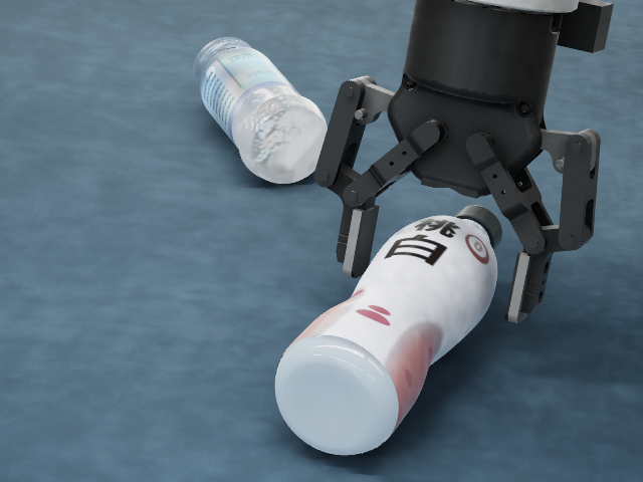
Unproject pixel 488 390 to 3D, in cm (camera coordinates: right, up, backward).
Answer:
(8.6, -7.7, -105.1)

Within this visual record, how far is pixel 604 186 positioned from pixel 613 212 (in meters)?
0.036

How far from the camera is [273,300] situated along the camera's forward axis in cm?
111.8

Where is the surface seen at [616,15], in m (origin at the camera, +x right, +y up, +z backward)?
(0.224, 0.171, -1.551)

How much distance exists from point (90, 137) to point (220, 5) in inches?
10.04

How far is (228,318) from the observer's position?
43.16 inches

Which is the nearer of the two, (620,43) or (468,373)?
(468,373)

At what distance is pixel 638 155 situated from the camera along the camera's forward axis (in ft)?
4.351

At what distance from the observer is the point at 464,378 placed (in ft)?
3.479

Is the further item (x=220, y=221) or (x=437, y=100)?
(x=220, y=221)

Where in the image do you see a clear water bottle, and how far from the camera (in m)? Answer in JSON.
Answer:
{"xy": [246, 87], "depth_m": 1.252}

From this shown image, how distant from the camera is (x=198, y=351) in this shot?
1063 mm

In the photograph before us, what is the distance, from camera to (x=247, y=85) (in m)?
1.254

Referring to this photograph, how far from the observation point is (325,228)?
47.22 inches

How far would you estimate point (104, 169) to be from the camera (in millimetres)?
1247

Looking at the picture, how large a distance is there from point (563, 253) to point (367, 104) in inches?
7.40

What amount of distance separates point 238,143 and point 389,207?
0.101 metres

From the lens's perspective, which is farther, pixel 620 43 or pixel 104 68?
pixel 620 43
